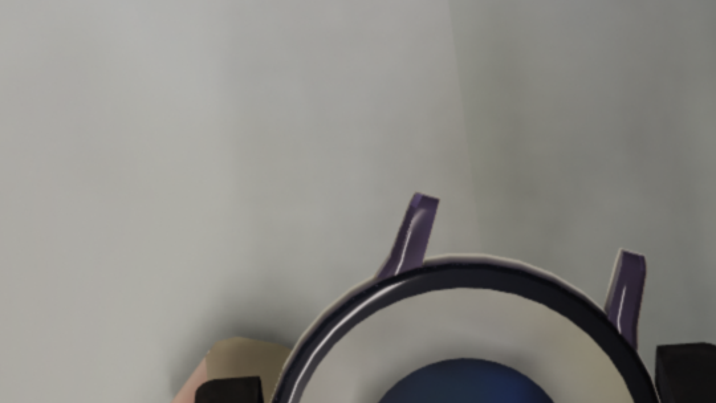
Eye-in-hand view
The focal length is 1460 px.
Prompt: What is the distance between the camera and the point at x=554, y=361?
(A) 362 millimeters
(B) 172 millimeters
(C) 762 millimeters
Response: (B)

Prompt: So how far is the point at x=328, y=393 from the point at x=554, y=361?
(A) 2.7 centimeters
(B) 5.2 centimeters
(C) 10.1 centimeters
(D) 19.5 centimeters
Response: (A)

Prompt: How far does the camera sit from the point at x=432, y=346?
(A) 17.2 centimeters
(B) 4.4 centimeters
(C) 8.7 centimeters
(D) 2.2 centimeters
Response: (A)

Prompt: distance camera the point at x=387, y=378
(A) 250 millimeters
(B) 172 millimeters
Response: (B)

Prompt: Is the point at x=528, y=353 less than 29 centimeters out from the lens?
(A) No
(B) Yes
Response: (B)

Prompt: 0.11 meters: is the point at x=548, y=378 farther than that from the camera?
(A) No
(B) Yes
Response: (B)

